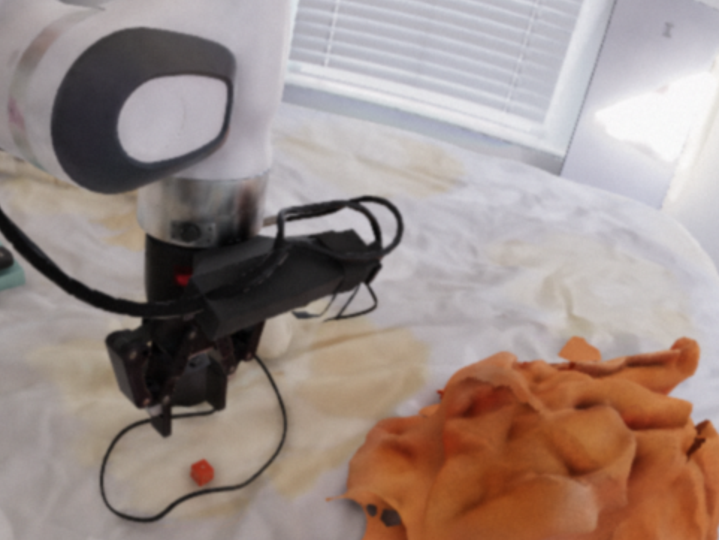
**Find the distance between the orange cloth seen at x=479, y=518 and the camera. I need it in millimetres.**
From the viewpoint of this photo, the orange cloth seen at x=479, y=518 is 435 millimetres away.

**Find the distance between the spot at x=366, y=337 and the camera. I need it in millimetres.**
From the viewpoint of this photo, the spot at x=366, y=337 is 802 millimetres away.

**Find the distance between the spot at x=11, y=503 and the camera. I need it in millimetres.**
From the viewpoint of this photo, the spot at x=11, y=503 is 484 millimetres away.

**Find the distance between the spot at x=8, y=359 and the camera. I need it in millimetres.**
From the viewpoint of this photo, the spot at x=8, y=359 is 620 millimetres away.

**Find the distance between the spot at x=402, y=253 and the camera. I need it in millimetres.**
From the viewpoint of this photo, the spot at x=402, y=253 is 1031 millimetres away.

